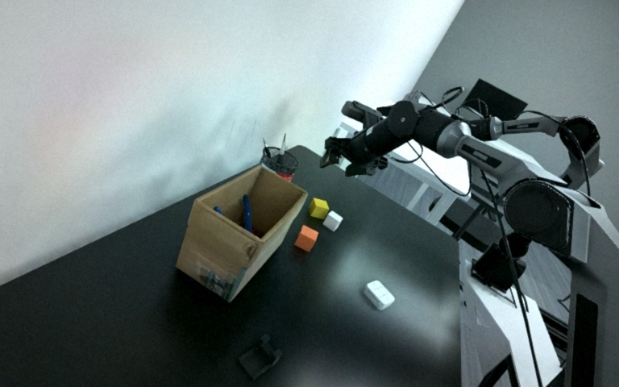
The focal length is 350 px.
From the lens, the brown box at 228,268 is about 502 mm away.
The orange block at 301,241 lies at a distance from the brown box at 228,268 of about 235 mm.
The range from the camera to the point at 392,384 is 539 mm.
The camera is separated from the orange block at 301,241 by 715 mm.
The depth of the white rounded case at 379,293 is 679 mm.
